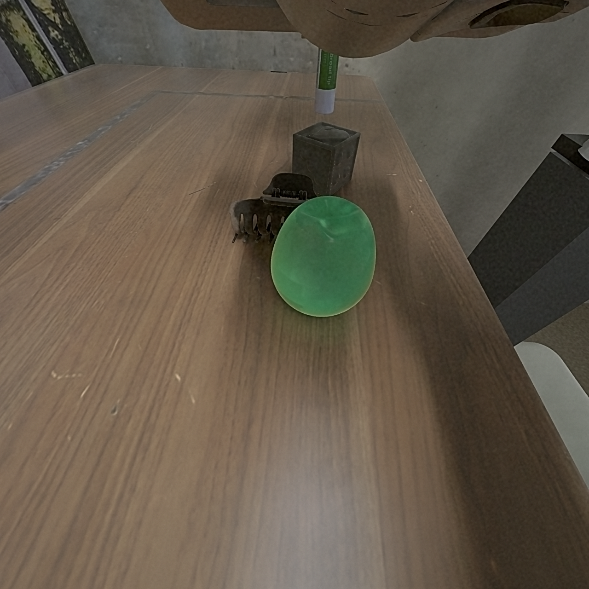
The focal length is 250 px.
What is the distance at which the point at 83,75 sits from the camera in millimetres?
594

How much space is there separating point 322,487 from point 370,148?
41.3cm

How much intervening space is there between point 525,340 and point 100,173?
1.601m

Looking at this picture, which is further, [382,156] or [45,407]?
[382,156]

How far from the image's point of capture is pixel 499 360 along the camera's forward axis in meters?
0.166

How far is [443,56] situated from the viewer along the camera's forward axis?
0.627 meters

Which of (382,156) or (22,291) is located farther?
(382,156)

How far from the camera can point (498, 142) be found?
0.763m

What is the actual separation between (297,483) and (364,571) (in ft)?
0.135

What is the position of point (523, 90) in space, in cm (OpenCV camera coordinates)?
(61.7, -54.8, 66.7)

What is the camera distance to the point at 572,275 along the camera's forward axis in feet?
1.314

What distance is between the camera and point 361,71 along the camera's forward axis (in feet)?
2.156

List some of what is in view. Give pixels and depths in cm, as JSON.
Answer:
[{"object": "green ball", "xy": [339, 261], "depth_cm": 13.1}, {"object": "green marker", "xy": [325, 60], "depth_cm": 19.9}, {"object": "dark gray block", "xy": [312, 144], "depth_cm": 25.7}]

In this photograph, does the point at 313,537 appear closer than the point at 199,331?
Yes

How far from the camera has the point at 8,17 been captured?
0.499m

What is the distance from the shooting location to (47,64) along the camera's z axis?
1.892ft

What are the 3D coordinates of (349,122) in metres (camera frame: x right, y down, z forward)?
(0.097, -0.305, 0.440)

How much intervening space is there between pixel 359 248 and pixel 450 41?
0.834 meters
